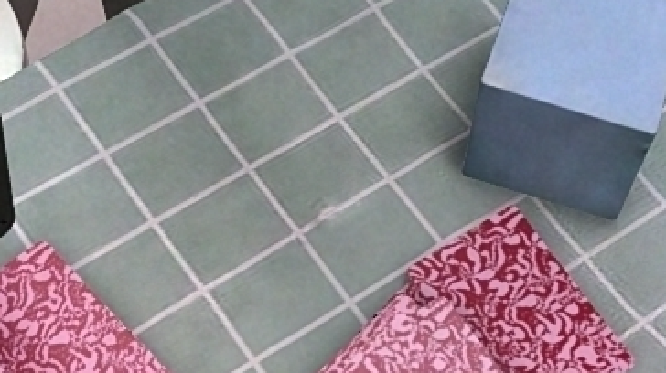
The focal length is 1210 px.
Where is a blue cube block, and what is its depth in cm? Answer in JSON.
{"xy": [560, 53], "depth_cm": 47.4}
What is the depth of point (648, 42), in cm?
48.0
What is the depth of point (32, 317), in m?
0.477
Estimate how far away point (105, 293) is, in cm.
49.0
